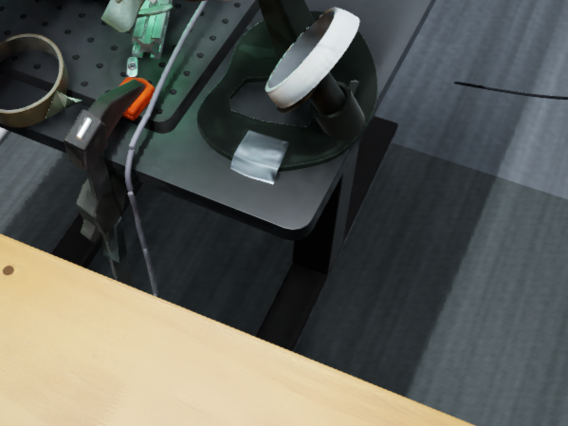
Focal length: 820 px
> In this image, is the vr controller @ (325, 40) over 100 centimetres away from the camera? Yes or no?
No
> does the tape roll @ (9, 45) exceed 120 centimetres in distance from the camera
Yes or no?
No
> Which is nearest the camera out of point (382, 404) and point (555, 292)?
Point (382, 404)
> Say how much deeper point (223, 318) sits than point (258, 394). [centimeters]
100.3 centimetres
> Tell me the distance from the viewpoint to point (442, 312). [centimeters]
158.2 centimetres
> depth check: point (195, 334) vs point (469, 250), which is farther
Point (469, 250)
